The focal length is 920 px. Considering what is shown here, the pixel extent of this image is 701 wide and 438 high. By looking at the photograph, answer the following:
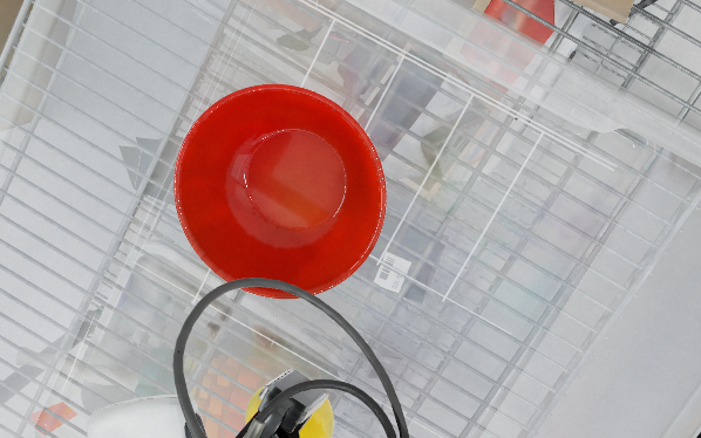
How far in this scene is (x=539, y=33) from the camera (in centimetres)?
102.0

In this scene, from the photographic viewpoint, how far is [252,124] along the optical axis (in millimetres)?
698

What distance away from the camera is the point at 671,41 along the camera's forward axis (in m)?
1.323

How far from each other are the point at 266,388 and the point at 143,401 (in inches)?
3.99

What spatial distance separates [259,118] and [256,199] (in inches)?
2.64

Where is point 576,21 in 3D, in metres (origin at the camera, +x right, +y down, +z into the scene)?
(0.261, -0.228, 1.060)

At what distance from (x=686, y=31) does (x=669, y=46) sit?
1.18 inches

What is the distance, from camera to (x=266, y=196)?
2.362 ft

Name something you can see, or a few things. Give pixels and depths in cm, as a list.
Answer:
- red bowl [271,185]: 71.7 cm

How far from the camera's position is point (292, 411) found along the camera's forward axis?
23.36 inches

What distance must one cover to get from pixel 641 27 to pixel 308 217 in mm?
806

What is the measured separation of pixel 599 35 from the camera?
52.67 inches

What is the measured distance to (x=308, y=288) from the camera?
0.676 metres

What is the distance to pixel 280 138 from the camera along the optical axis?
2.320 feet

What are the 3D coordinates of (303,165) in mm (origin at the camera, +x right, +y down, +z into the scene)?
(-37, -41, 709)
